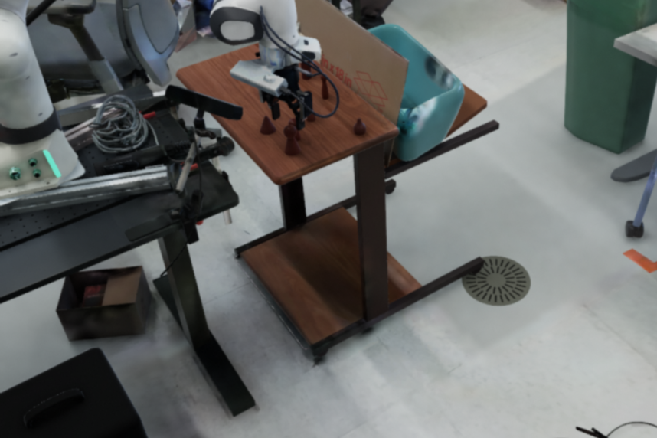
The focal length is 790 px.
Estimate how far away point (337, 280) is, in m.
2.522
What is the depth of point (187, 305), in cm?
222.5
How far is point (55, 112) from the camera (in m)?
1.713
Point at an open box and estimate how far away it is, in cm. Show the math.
Location: (122, 289)
Opposite edges: (56, 308), (151, 298)
Apparent span = √((151 − 56)² + (308 − 298)²) = 96 px
Physical span ≈ 28.3 cm
Distance from the camera = focal length × physical span / apparent span = 790 × 28.3 / 96 = 232.9 cm
